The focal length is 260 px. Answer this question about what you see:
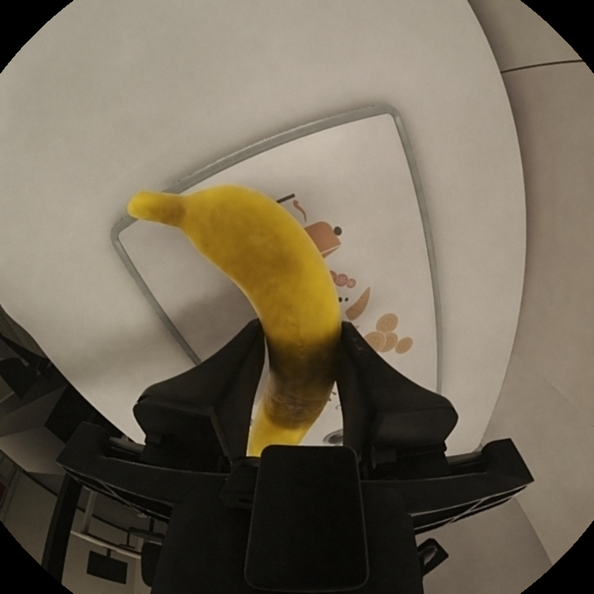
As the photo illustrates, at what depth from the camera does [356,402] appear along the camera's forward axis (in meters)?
0.07

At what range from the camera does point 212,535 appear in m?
0.03

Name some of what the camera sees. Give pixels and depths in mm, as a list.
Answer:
- yellow banana [219,223]: 76 mm

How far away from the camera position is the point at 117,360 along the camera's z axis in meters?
0.20

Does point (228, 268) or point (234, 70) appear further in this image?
point (234, 70)

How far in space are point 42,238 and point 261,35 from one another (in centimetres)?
23.6

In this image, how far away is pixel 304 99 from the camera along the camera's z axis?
0.443 ft

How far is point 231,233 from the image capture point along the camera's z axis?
77mm

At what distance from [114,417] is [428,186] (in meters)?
0.42

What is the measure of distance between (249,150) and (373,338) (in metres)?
0.18

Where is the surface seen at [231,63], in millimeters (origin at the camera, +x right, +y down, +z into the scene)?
(-43, -155, 115)

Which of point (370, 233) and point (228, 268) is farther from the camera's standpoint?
point (370, 233)

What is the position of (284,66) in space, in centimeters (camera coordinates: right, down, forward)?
(-0.9, -15.3, 12.2)

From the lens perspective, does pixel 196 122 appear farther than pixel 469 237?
No

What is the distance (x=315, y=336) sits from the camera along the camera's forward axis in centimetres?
9.3

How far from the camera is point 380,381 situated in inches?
2.78

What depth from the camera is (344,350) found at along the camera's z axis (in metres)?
0.10

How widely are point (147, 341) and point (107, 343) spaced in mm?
47
